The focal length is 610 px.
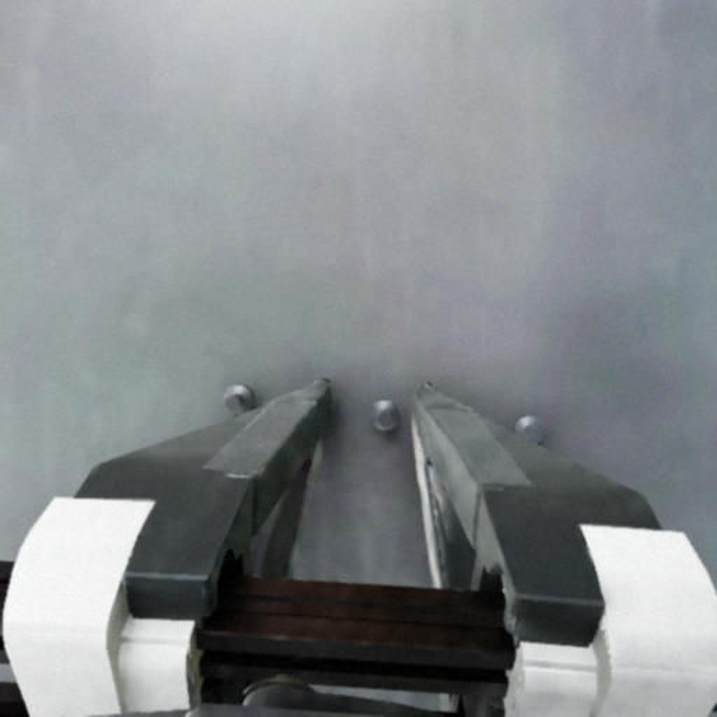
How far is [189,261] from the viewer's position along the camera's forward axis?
16.6 centimetres

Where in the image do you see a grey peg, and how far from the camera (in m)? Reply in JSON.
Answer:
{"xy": [385, 416], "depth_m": 0.158}

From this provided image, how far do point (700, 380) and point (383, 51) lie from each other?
0.397 ft

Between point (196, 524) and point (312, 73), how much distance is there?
0.409 feet

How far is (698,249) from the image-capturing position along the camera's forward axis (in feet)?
0.521

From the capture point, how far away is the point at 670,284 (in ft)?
0.525

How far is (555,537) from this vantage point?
82mm

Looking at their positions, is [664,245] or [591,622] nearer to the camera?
[591,622]

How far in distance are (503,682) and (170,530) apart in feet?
0.163

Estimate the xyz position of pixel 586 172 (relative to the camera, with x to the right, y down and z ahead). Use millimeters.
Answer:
(60, -49, 159)

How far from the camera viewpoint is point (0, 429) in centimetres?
17.3

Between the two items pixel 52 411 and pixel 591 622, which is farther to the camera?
pixel 52 411

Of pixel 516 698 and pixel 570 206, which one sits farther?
pixel 570 206

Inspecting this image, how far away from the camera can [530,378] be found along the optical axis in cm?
16.4

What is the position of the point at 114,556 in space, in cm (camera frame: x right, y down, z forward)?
(-3.2, 2.6, 7.8)

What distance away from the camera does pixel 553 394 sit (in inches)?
6.46

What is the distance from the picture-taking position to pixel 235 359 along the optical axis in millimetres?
168

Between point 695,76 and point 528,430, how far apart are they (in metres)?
0.100
